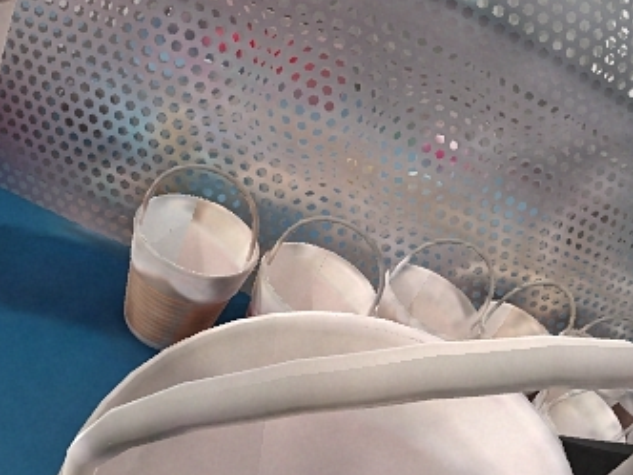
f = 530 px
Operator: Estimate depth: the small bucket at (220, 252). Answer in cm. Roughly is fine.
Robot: 33 centimetres
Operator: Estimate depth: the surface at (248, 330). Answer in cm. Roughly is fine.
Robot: 8 centimetres
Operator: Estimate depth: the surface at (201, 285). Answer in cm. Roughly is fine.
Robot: 27 centimetres
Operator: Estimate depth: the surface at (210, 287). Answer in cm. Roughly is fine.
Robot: 27 centimetres
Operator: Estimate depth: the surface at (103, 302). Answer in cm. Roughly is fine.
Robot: 32 centimetres
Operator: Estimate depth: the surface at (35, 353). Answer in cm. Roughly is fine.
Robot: 26 centimetres
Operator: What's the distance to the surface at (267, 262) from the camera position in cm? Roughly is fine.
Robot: 31 centimetres
